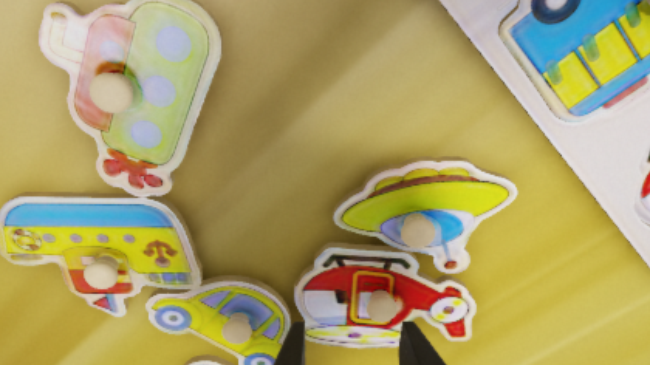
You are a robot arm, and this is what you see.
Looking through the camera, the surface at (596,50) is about 13.0 centimetres away.
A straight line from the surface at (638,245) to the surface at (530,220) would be 4.1 centimetres long.
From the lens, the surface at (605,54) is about 13.1 centimetres away.
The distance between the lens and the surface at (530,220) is 17.0 centimetres.
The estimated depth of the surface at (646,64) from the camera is 13.2 centimetres.
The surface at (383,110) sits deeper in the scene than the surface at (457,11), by 2.1 centimetres.
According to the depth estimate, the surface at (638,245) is 16.9 centimetres from the camera.
